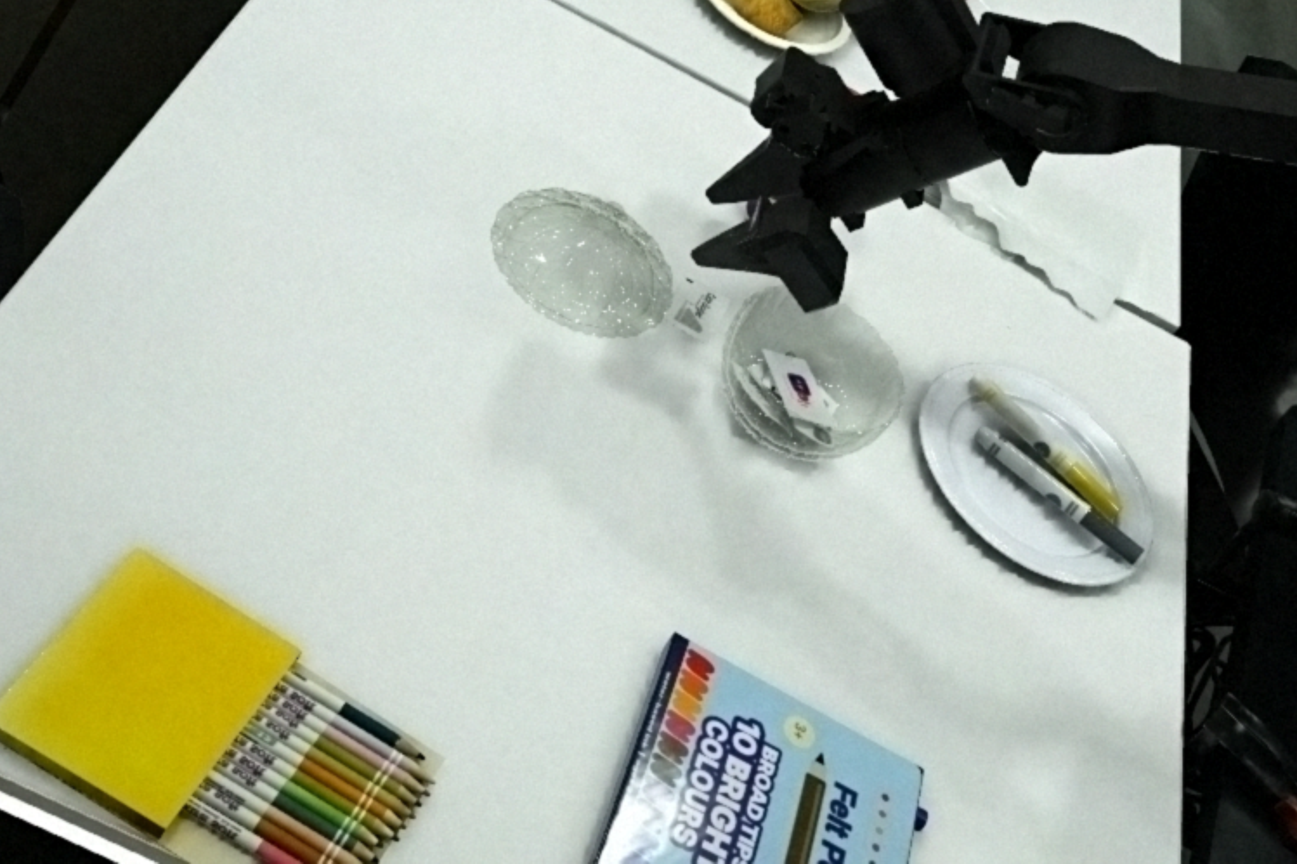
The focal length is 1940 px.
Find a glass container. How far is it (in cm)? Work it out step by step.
Location: (774, 318)
Opposite edges: (721, 351), (903, 407)
Size in the image = √((903 - 721)² + (407 - 351)²) = 190 px
Real size ≈ 12.4 cm
Distance from the camera = focal length × real size / size in the image = 1940 × 12.4 / 190 = 126.6 cm
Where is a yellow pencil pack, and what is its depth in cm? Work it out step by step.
Location: (129, 656)
Opposite edges: (150, 837), (278, 636)
Size in the image = √((278 - 150)² + (837 - 636)²) = 238 px
Real size ≈ 11.9 cm
Distance from the camera = focal length × real size / size in the image = 1940 × 11.9 / 238 = 97.0 cm
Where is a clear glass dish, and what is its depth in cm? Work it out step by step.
Location: (534, 233)
Opposite edges: (490, 236), (672, 288)
Size in the image = √((672 - 490)² + (288 - 236)²) = 189 px
Real size ≈ 12.7 cm
Distance from the camera = focal length × real size / size in the image = 1940 × 12.7 / 189 = 130.4 cm
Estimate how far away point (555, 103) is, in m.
1.399
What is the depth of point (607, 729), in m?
1.042
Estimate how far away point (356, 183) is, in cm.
124.5
